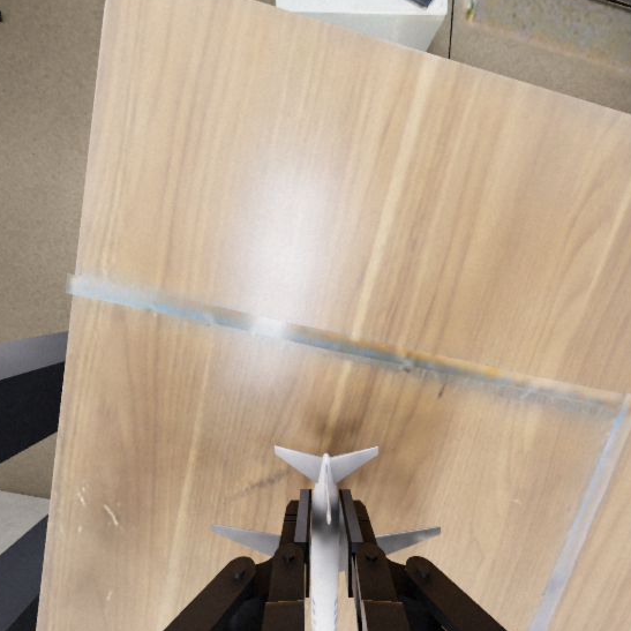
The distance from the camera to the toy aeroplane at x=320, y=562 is 12 cm.
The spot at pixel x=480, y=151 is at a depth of 17 cm.
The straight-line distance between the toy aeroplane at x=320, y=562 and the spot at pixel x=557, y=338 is 24 cm.
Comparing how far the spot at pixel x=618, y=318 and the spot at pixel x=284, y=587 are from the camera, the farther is the spot at pixel x=618, y=318.
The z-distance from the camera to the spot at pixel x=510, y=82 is 17 cm.
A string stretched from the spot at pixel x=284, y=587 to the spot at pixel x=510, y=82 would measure 31 cm.
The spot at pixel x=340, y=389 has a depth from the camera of 19 cm.
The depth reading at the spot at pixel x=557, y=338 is 19 cm.
